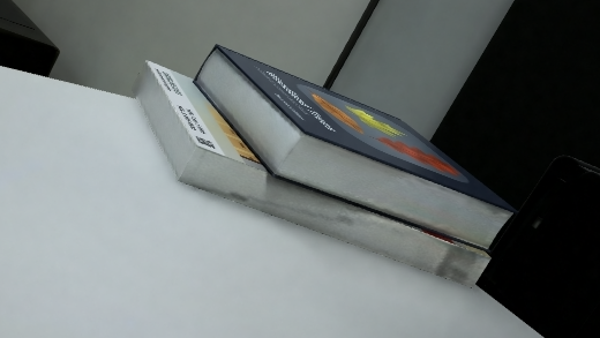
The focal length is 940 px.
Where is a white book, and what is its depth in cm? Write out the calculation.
Location: (195, 122)
Opposite edges: (137, 101), (424, 271)
Apparent span = sqrt((424 - 137)^2 + (271 - 101)^2) = 334 px
Real span: about 28.8 cm
Depth = focal length * real span / apparent span = 940 * 28.8 / 334 = 81.1 cm
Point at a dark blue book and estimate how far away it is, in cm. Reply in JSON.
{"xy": [300, 128], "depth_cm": 71.2}
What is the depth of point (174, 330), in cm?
48.7
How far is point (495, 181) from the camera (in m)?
1.223
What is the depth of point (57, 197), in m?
0.574
